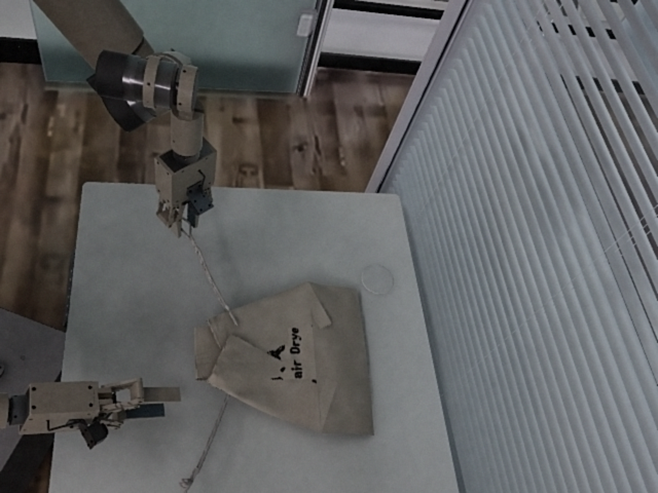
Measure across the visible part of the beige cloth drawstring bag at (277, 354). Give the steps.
Real size ≈ 28.7 cm
Edges: (195, 354), (366, 356)
Size in the image = √((366 − 195)² + (356 − 354)²) = 171 px
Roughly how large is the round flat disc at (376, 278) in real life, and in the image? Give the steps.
Real size ≈ 6.2 cm
Edges: (366, 268), (389, 291)
Size in the image = √((389 − 366)² + (291 − 268)²) = 33 px
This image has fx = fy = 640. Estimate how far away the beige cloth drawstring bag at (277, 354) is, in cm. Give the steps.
Depth = focal length × real size / size in the image = 640 × 28.7 / 171 = 107.4 cm
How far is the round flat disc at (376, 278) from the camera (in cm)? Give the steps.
Depth = focal length × real size / size in the image = 640 × 6.2 / 33 = 120.2 cm
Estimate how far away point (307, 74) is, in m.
2.374
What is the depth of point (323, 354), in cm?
104.1
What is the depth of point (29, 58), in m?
2.256
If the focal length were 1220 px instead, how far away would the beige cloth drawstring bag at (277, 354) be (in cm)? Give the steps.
Depth = focal length × real size / size in the image = 1220 × 28.7 / 171 = 204.8 cm
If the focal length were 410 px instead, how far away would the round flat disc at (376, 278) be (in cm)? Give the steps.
Depth = focal length × real size / size in the image = 410 × 6.2 / 33 = 77.0 cm
